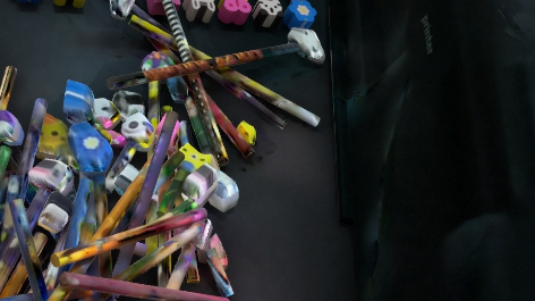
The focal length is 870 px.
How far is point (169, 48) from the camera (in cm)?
60.6
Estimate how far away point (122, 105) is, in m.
0.562
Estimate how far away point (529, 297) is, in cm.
44.9
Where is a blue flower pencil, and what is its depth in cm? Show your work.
Pixel: (96, 147)
Opposite edges: (78, 123), (103, 174)
Apparent size = sqrt((103 - 78)**2 + (174 - 123)**2) = 57 px
True size ~ 3.3 cm
Depth = focal length * true size / apparent size = 870 * 3.3 / 57 = 50.4 cm
